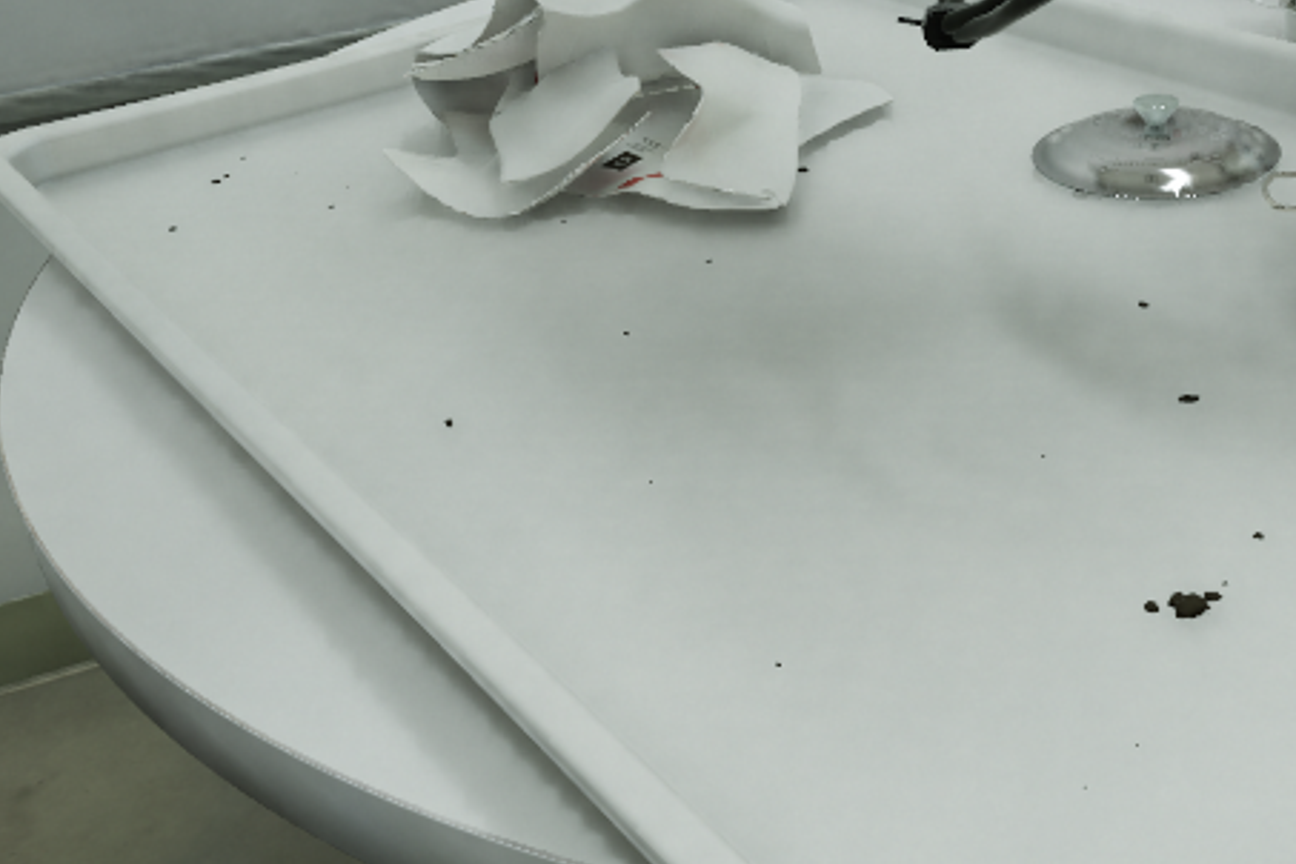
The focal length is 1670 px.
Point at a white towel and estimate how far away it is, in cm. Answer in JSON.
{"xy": [710, 133], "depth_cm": 65.0}
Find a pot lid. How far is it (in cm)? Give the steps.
Position in the image: (1085, 158)
Opposite edges: (1033, 147), (1280, 147)
Size in pixels = 1280 - 1033 = 247 px
Real size ≈ 9.6 cm
Depth = focal length × real size / size in pixels = 1670 × 9.6 / 247 = 64.9 cm
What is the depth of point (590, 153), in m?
0.66
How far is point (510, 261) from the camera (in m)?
0.61
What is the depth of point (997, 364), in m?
0.52
